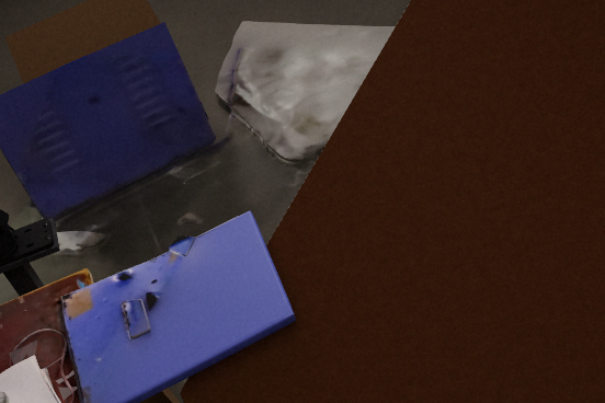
The physical width of the dark blue slotted panel seen at (94, 123) comes out to 0.61m.
The range from the camera to the dark blue slotted panel seen at (94, 123) is 3.47m.
